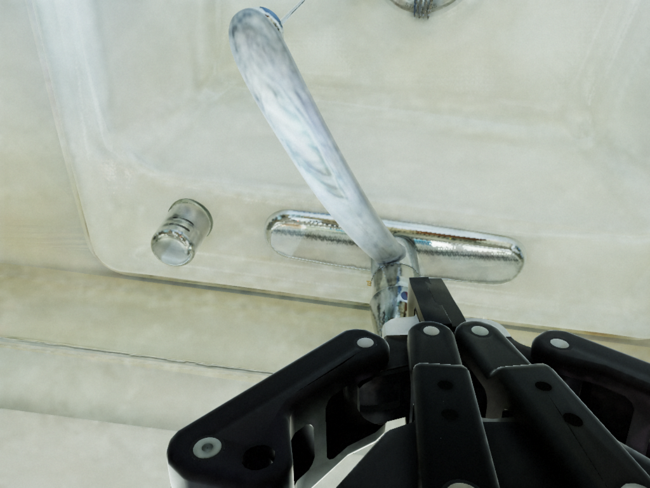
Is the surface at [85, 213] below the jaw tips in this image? No.
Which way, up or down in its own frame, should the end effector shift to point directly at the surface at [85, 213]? Move down.
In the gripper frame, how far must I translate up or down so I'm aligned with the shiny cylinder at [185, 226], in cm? Go 4.4 centimetres down.
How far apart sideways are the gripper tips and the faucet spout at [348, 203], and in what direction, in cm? 2.3 centimetres to the left or so.
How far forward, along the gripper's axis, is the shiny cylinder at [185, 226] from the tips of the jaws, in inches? 9.5 inches more.
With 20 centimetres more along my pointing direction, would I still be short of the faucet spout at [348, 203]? No.
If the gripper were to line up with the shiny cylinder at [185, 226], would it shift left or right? Left.
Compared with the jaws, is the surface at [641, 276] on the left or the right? Confirmed: right.
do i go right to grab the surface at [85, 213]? No.
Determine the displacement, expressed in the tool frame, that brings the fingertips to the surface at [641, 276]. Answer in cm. Shift 27.1 centimetres to the right, 10.2 centimetres down and 27.3 centimetres forward.
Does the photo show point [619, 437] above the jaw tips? No.
